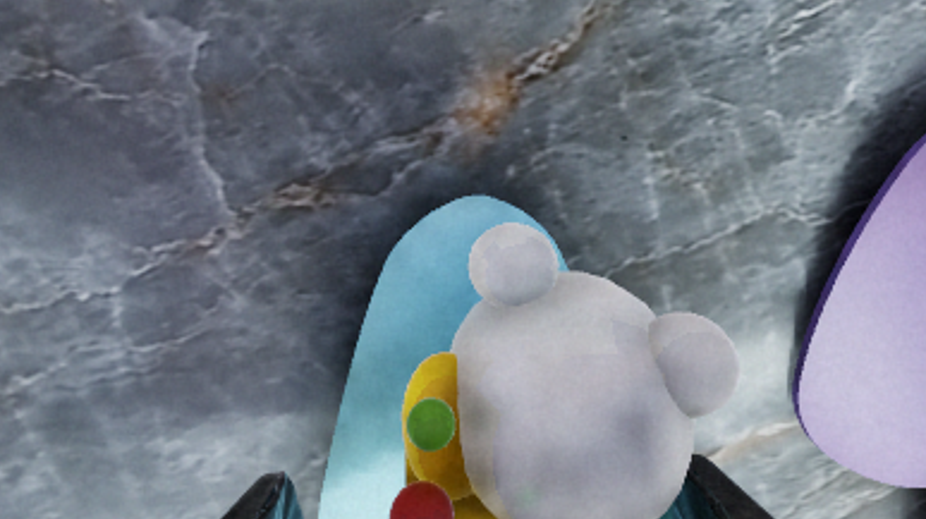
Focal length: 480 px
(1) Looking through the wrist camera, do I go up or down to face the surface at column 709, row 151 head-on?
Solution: up
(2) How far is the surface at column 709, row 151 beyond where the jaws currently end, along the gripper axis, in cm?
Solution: 3.9 centimeters
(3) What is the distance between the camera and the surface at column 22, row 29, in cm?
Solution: 10.1 centimeters
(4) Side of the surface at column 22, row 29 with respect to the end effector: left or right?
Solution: left
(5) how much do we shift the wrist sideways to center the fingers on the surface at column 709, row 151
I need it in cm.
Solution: right by 5.2 centimeters
